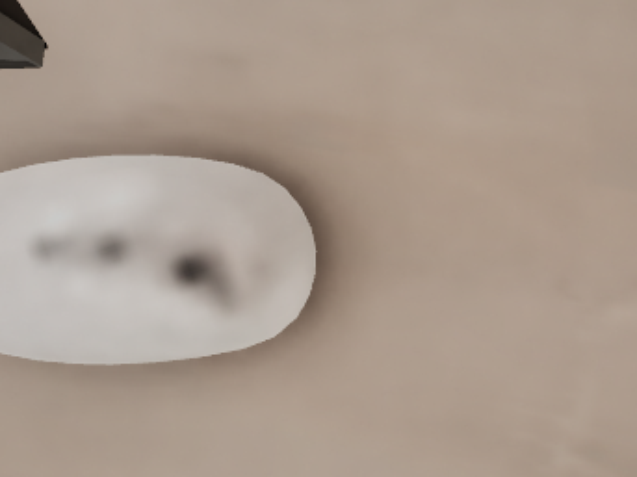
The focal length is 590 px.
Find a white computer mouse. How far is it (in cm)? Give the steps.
Pixel: (244, 234)
Edge pixels: (117, 156), (117, 363)
Size in the image = 363 − 156 = 207 px
Real size ≈ 5.9 cm
Depth = focal length × real size ÷ size in the image = 590 × 5.9 ÷ 207 = 16.8 cm
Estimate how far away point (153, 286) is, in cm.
16.1
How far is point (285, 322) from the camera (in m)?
0.177
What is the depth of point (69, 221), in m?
0.160
